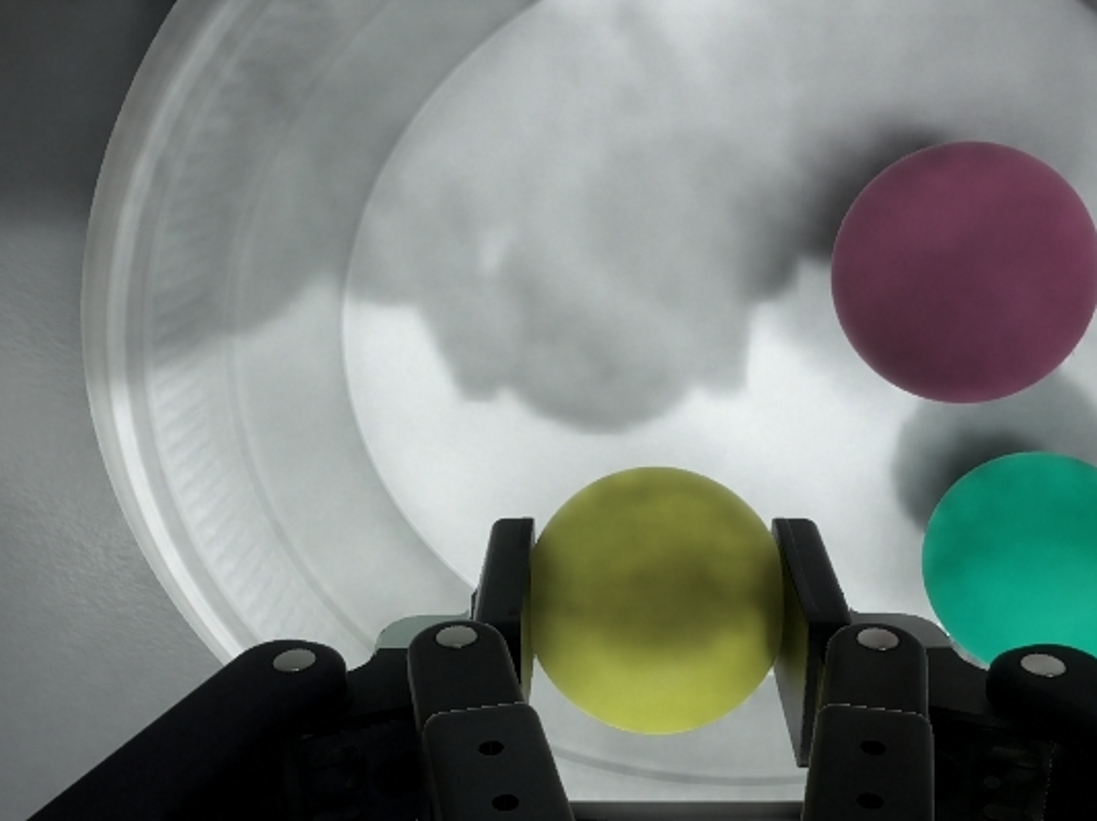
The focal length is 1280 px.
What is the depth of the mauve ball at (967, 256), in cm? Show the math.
Actual span ≈ 3.9 cm
Edges: (967, 139), (967, 402)
Span in the image = 402 - 139 = 263 px
Distance = focal length · actual span / span in the image = 1280 · 3.9 / 263 = 19.0 cm
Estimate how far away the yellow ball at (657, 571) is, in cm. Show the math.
Actual span ≈ 3.8 cm
Edges: (657, 467), (657, 734)
Span in the image = 734 - 467 = 267 px
Distance = focal length · actual span / span in the image = 1280 · 3.8 / 267 = 18.2 cm
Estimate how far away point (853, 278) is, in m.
0.19
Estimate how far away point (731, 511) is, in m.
0.18
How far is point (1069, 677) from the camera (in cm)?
14.7
